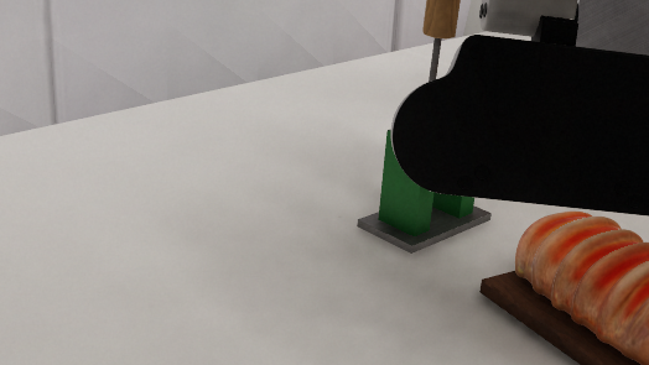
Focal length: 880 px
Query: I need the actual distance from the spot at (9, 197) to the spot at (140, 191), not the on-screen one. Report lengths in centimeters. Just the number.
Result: 7.6
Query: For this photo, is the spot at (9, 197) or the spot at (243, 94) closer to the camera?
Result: spot at (9, 197)
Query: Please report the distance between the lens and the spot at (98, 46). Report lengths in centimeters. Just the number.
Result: 66.4
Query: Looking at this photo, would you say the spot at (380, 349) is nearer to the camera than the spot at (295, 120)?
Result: yes
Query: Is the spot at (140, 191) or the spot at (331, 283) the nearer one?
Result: spot at (331, 283)
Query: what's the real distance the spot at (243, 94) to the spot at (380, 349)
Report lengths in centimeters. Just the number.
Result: 38.8
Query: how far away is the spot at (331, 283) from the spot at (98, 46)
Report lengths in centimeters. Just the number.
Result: 30.5
